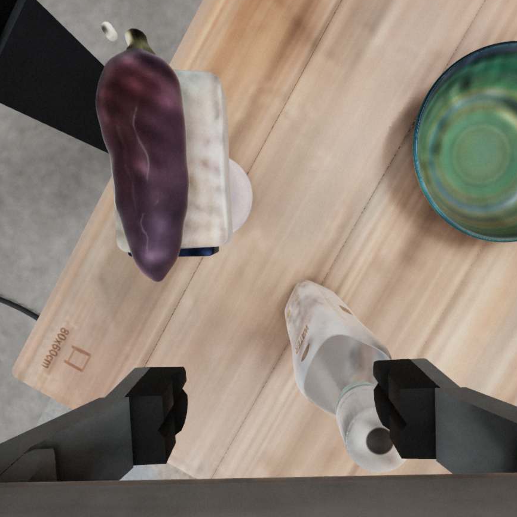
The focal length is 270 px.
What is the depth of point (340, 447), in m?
0.344
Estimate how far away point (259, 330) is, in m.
0.340
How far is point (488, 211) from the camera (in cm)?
31.6
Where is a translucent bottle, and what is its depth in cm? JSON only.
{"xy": [315, 324], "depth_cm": 19.4}
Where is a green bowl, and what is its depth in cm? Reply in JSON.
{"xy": [491, 145], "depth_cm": 31.7}
